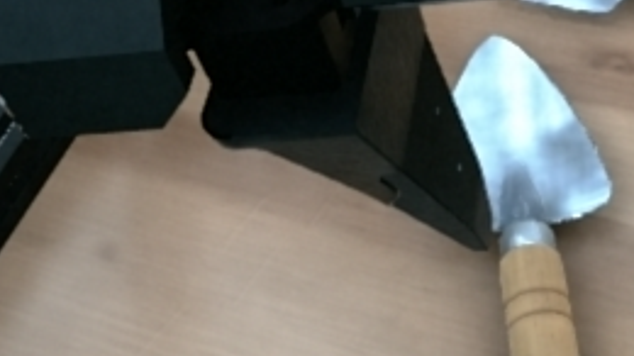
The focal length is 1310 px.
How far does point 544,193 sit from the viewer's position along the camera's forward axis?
0.358 m

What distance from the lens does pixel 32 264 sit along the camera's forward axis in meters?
0.397

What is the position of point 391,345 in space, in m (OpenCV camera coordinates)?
(0.020, 0.044, 0.348)

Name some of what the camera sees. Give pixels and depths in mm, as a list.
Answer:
- garden trowel (503, 98): 382 mm

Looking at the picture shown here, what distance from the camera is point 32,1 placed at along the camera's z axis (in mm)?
219

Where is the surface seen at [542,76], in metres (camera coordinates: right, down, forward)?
(0.066, -0.030, 0.382)

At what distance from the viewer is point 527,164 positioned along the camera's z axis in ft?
1.201

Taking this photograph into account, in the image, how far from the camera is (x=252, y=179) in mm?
394

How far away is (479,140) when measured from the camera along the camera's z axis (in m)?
0.374

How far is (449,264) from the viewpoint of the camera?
357 millimetres

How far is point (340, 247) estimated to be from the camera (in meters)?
0.371
